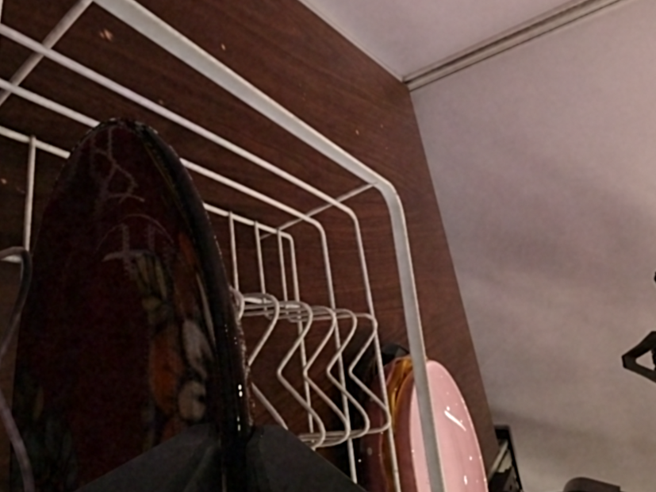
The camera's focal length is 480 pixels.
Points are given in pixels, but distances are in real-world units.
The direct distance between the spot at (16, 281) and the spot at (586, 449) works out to 97.7 centimetres.
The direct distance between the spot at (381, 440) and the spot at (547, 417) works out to 63.4 centimetres.
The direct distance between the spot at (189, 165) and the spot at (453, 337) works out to 65.9 centimetres.
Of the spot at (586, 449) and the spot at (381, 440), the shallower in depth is the spot at (381, 440).
